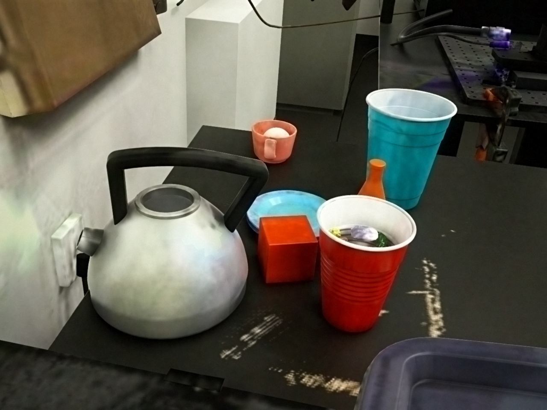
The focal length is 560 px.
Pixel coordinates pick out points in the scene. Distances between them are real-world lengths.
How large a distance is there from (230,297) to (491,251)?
29.5 cm

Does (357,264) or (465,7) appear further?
(465,7)

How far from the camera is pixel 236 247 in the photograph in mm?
467

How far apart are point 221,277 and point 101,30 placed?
2.268ft

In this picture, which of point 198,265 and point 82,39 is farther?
point 82,39

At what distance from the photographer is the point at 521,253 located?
1.917ft

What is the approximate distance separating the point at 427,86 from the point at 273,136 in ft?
1.43

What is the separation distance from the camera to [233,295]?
460 mm

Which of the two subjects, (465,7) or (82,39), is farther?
(465,7)

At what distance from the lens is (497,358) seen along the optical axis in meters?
0.31

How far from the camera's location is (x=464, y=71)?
1069 millimetres

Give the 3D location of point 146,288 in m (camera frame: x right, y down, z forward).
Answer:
(-0.096, 0.064, 0.422)

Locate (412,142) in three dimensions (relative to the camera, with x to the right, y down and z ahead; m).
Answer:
(0.145, -0.066, 0.583)

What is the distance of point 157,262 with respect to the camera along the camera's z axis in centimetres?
42.3

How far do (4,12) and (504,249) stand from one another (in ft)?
2.27

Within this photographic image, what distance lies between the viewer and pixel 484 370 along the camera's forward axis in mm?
307

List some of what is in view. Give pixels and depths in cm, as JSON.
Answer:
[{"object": "salmon pink cup", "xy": [283, 148], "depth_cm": 71.2}, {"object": "grey kettle", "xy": [166, 267], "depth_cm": 42.3}, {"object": "red cube", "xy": [278, 257], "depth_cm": 50.1}, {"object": "red cup", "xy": [356, 273], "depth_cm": 42.3}]

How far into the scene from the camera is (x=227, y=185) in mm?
670
